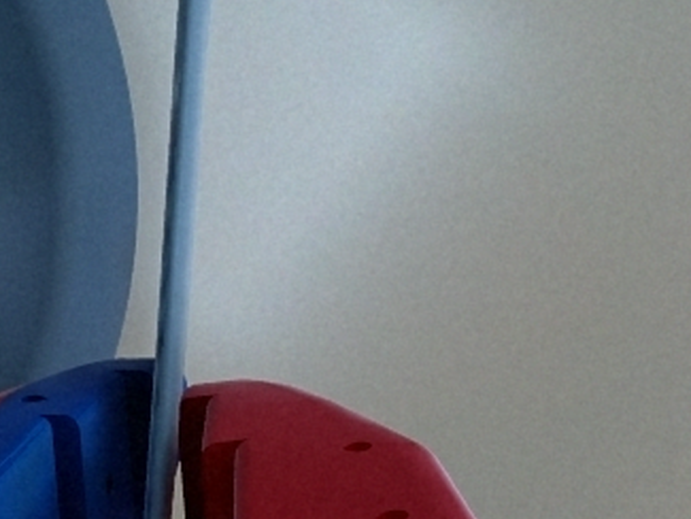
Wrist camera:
The extra depth of the spot at pixel <45, 286> over the spot at pixel <298, 434> is 11.8cm.
As far as I can tell, the spot at pixel <41, 258> is 20.4cm from the camera.
The image puts the spot at pixel <37, 337> at a depth of 20.5cm.
